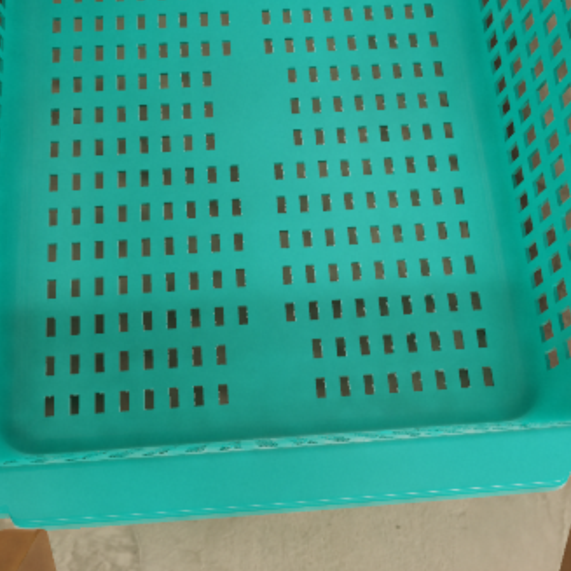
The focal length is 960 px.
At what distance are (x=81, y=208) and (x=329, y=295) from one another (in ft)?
0.342

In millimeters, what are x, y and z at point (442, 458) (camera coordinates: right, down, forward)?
(40, 44, 246)

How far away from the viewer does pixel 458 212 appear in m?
0.386

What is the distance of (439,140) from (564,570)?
0.991 feet

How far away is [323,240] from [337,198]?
0.064 feet

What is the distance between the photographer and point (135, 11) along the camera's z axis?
1.368 ft

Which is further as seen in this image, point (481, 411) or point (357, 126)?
point (357, 126)

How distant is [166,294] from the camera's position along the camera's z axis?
1.212 feet

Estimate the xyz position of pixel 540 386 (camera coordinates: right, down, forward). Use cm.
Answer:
(9.4, 3.7, 35.3)

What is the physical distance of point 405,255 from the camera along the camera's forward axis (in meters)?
0.379

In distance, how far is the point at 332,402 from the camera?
14.02 inches

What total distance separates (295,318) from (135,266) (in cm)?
6.6

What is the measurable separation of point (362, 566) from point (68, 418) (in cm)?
11.8

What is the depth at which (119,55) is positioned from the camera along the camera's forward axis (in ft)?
1.354

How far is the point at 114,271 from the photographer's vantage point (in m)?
0.372

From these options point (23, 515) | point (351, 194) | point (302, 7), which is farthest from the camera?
point (302, 7)

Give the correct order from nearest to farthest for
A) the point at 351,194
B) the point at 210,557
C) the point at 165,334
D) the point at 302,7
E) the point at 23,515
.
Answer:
the point at 23,515 < the point at 210,557 < the point at 165,334 < the point at 351,194 < the point at 302,7

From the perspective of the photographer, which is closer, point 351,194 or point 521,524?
point 521,524

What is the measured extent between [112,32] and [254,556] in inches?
8.89

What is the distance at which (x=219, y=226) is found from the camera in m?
0.381

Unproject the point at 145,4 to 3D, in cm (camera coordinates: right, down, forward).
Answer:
(-6.1, -12.3, 41.9)

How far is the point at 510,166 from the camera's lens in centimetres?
37.9

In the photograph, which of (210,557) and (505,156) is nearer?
(210,557)
